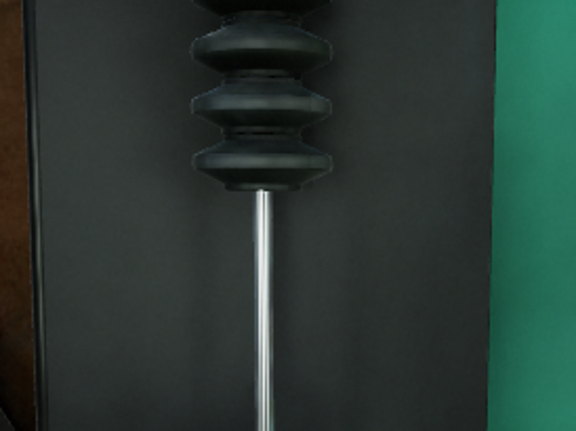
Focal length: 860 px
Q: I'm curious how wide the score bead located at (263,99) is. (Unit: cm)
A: 1.2 cm
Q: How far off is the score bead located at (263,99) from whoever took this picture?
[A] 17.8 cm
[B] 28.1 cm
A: A
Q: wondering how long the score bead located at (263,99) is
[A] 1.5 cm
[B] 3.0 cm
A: B
